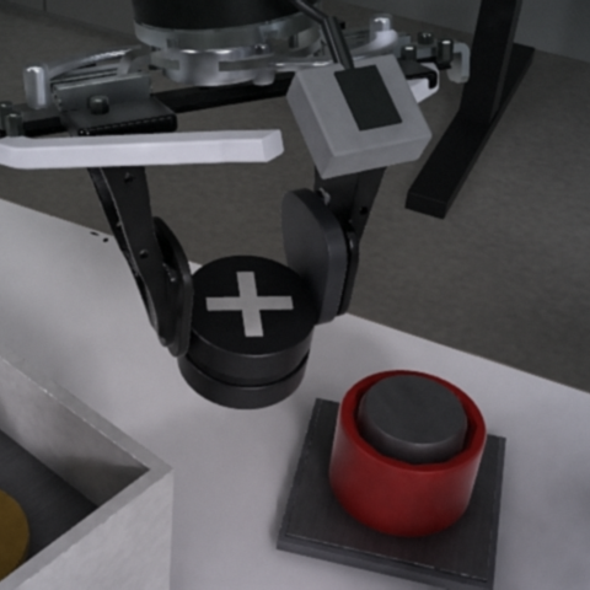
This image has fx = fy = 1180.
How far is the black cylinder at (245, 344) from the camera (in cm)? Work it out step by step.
True size ~ 5.5 cm
Endpoints: (234, 409), (261, 257)
Size in pixels = sqrt((261 - 234)**2 + (409 - 257)**2) = 154 px
Distance from the camera = focal length * true size / size in pixels = 1180 * 5.5 / 154 = 42.1 cm
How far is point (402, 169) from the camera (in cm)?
211.4
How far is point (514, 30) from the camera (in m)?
2.11
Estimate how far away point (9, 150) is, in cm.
33.5
